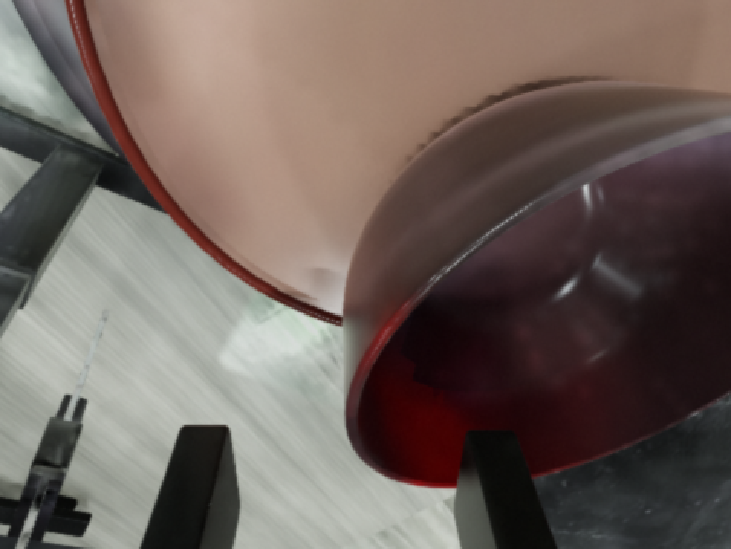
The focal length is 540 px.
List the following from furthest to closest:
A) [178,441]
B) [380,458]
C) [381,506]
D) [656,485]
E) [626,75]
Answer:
[381,506] → [656,485] → [626,75] → [380,458] → [178,441]

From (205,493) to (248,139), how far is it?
3.30 inches

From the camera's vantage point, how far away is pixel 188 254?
1129 mm

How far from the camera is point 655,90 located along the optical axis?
0.086 metres

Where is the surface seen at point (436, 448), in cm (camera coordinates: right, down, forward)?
(1.8, 4.5, 14.3)

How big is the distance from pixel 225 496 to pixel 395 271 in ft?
0.140

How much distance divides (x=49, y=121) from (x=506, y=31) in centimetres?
103.1

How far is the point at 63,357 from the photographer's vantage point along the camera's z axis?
1.198m

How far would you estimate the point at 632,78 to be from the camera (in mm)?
141

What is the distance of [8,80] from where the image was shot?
89.2cm

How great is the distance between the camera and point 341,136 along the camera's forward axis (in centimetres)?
13.3

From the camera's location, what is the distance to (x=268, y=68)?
121 millimetres

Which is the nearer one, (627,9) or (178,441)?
(178,441)

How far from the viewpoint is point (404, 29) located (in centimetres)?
12.3

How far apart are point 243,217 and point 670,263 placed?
0.378 ft

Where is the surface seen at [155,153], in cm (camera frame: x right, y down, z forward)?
(-5.0, -2.9, 12.6)

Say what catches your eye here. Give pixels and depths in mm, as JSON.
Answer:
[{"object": "bowl", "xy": [503, 279], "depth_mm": 163}]

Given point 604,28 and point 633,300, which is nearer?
point 604,28
